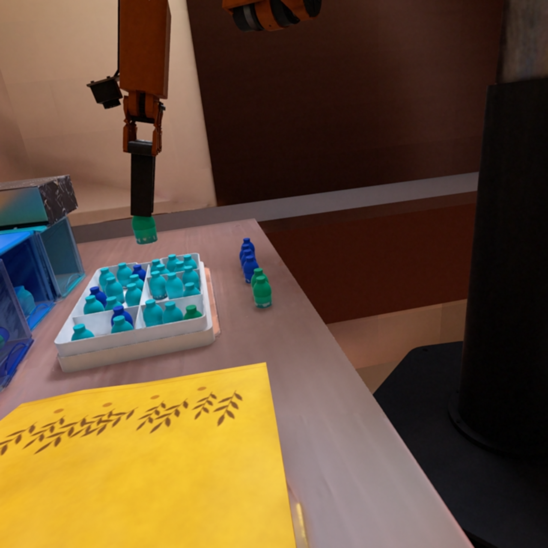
[INFO] farther from lens, the small green container at (141, 225) or the marble patterned box at (27, 206): The marble patterned box
[INFO] farther object (the teal container at (62, 247) | the spot at (157, 532)): The teal container at (62, 247)
[INFO] the spot at (117, 456) or the spot at (499, 511) in front: The spot at (117, 456)
[INFO] distance from the teal container at (62, 247) to the marble patterned box at (27, 206): 8.6 cm
[INFO] the spot at (512, 513) z-depth: 57.9 cm
[INFO] 3D distance between the spot at (52, 216) and the spot at (499, 511): 81.8 cm
[INFO] viewer distance to the spot at (473, 323): 65.9 cm
